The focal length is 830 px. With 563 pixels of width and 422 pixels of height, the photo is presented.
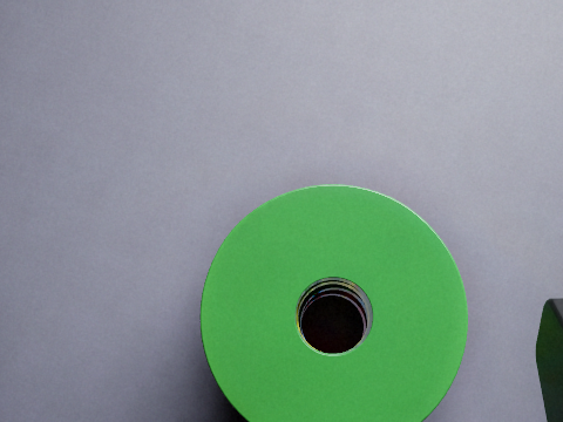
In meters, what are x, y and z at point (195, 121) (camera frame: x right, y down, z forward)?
(-0.018, -0.019, 0.177)

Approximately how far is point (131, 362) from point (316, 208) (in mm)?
57

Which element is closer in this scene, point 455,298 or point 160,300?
point 455,298

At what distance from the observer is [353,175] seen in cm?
17.4

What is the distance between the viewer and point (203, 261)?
173 mm

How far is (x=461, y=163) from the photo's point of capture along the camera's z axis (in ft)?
0.568

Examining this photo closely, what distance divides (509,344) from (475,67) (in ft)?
0.193

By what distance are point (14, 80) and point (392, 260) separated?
0.094 m

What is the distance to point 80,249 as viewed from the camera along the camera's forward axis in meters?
0.174

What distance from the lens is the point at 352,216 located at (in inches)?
5.47

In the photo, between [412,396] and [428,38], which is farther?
[428,38]

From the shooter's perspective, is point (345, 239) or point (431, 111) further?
point (431, 111)

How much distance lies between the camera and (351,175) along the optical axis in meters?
0.174

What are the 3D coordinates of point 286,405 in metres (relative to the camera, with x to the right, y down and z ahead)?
(0.001, 0.032, 0.135)

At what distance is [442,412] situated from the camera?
166 mm

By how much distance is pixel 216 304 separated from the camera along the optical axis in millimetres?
138
